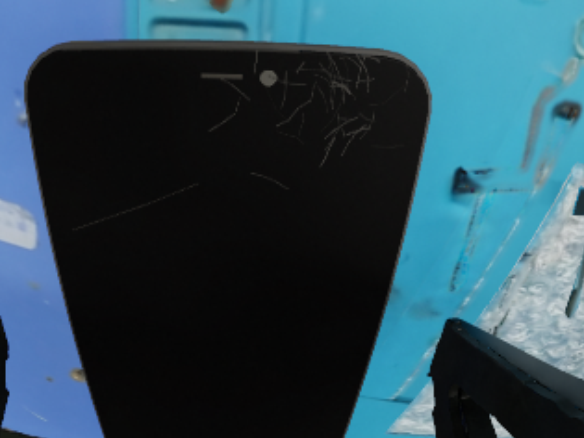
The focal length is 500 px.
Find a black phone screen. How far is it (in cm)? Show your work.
Position in the image: (214, 279)
Opposite edges: (56, 264), (398, 264)
Span in pixels = 398 - 56 = 342 px
Actual span ~ 7.1 cm
Depth = focal length * actual span / span in pixels = 500 * 7.1 / 342 = 10.4 cm
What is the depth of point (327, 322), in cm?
10.4
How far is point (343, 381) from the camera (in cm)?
11.4
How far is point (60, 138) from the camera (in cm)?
8.6
